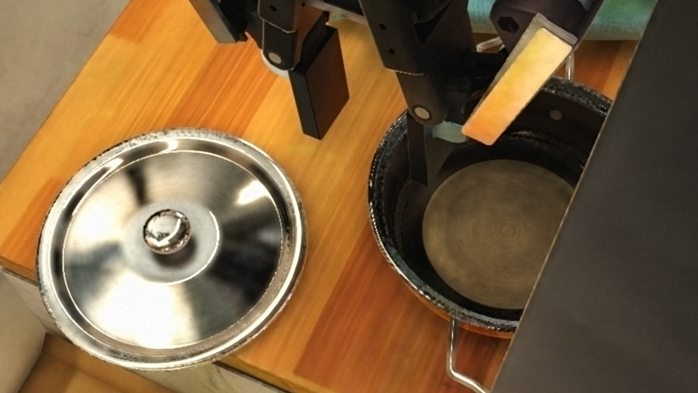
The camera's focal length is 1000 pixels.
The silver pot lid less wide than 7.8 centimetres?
No.
